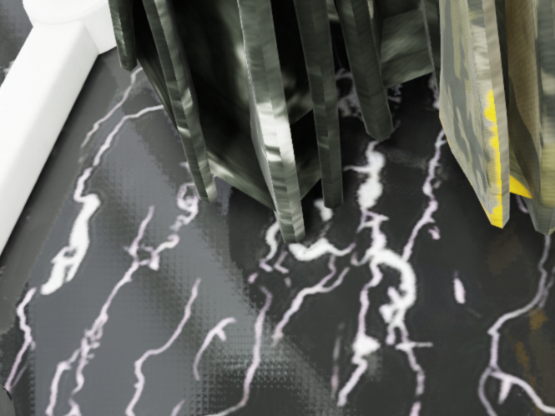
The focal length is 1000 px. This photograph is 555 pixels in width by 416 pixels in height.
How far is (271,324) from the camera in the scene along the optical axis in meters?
0.38

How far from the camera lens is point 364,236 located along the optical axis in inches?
15.38

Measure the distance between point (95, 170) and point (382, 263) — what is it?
0.492 feet

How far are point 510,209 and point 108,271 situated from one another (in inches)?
6.49

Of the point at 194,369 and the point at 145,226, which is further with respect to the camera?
the point at 145,226

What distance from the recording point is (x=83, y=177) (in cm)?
45.5

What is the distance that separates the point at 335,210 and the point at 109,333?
0.338ft

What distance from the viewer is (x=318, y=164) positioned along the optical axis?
0.40 m

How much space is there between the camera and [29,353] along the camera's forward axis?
1.312 ft

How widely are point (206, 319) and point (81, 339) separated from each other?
53mm

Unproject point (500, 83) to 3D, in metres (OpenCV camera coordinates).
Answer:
(0.061, -0.034, 0.276)

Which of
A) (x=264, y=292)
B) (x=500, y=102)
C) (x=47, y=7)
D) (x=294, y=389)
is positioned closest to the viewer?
(x=500, y=102)

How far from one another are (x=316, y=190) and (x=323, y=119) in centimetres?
6.1

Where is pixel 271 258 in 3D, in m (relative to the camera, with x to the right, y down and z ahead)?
(-0.002, 0.020, 0.396)

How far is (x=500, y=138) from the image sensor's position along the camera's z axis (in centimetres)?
29.1

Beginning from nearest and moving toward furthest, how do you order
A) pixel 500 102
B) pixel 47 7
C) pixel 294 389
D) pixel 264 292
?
pixel 500 102, pixel 294 389, pixel 264 292, pixel 47 7

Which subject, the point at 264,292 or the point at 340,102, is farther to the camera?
the point at 340,102

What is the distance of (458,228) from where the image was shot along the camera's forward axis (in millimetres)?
381

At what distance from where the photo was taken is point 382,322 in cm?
36.4

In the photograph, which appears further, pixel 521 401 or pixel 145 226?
pixel 145 226

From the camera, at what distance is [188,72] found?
383 millimetres

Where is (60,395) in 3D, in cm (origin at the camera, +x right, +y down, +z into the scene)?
(-8.4, 7.3, 38.3)

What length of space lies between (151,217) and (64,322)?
0.06 meters
